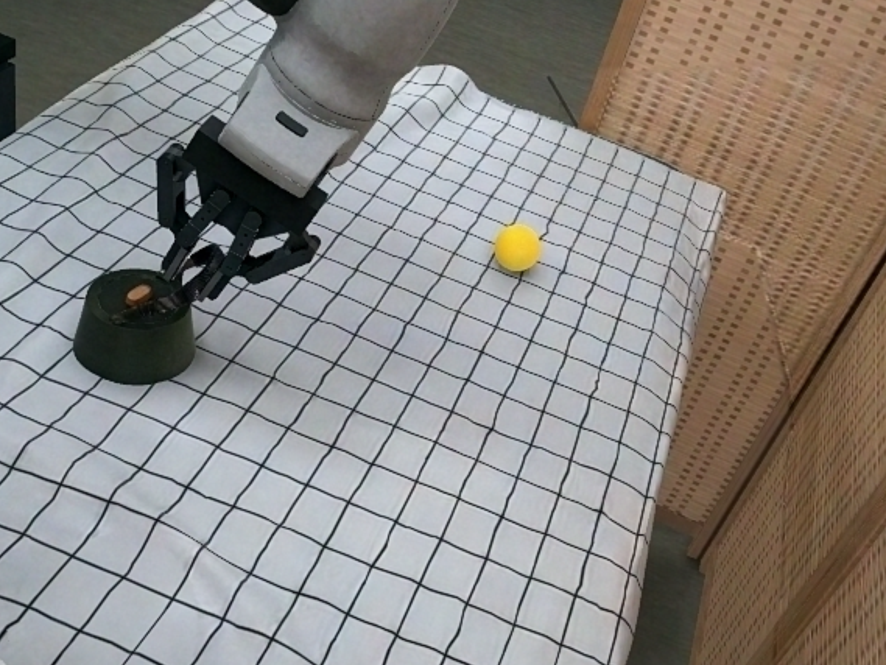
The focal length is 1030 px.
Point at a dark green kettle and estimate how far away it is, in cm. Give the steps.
Position in the image: (175, 344)
Edge pixels: (88, 289), (192, 321)
Span in the image = sqrt((192 - 88)**2 + (321 - 289)**2) = 109 px
Actual span ~ 8.4 cm
Distance = focal length * actual span / span in the image = 1030 * 8.4 / 109 = 79.4 cm
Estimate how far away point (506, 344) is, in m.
1.025
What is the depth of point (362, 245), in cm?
108.5
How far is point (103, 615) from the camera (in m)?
0.682
